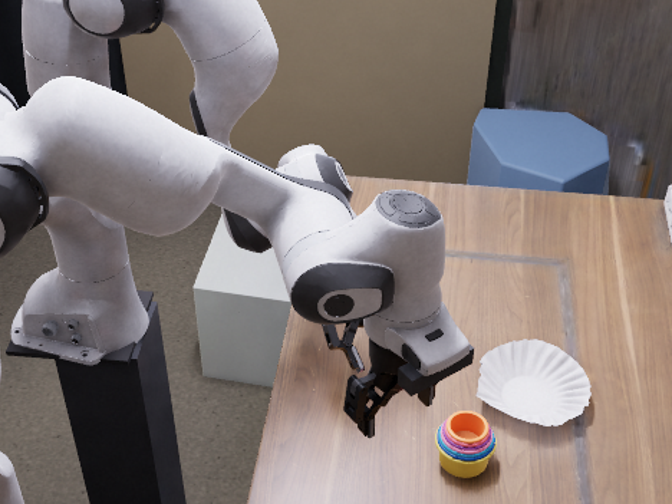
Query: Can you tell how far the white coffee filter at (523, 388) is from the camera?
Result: 5.3ft
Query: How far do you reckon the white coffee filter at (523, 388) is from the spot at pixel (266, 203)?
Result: 2.1ft
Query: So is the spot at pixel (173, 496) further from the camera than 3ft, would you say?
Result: yes
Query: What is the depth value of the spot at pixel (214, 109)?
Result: 4.4ft
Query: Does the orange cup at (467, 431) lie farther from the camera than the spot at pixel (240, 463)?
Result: no
